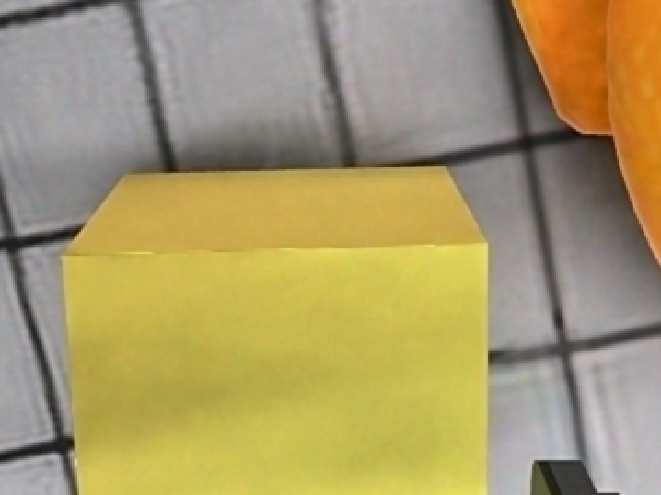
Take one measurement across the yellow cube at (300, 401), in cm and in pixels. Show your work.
Physical size ≈ 7.0 cm
Edges: (72, 408), (487, 397)
Size in the image = √((487 − 72)² + (408 − 397)²) = 415 px
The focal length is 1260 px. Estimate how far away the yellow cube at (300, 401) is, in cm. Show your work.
Distance from the camera = focal length × physical size / size in the image = 1260 × 7.0 / 415 = 21.3 cm
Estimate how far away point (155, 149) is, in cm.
27.6
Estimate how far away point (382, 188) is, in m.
0.254
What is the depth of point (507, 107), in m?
0.273
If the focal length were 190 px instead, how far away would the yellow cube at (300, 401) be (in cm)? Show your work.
Distance from the camera = focal length × physical size / size in the image = 190 × 7.0 / 415 = 3.2 cm
